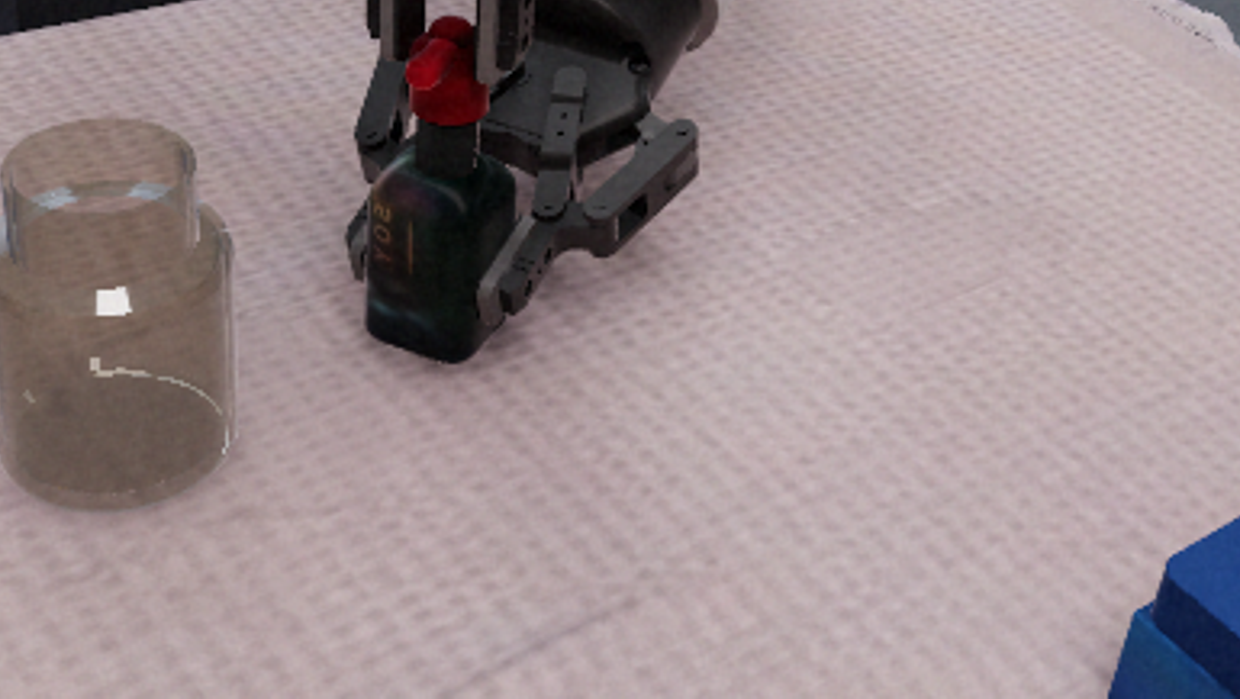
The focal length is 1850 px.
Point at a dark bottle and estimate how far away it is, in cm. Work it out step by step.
Position in the image: (417, 310)
Opposite edges: (367, 236), (501, 243)
Apparent size = √((501 - 367)² + (243 - 236)²) = 134 px
Actual size ≈ 4.7 cm
Distance from the camera = focal length × actual size / apparent size = 1850 × 4.7 / 134 = 64.9 cm
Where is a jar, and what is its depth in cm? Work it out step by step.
Position in the image: (72, 243)
Opposite edges: (99, 119), (113, 511)
Apparent size = √((113 - 99)² + (511 - 119)²) = 392 px
Actual size ≈ 12.4 cm
Distance from the camera = focal length × actual size / apparent size = 1850 × 12.4 / 392 = 58.5 cm
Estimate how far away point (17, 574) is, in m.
0.566
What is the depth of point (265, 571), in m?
0.581
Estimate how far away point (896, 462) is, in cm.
66.8
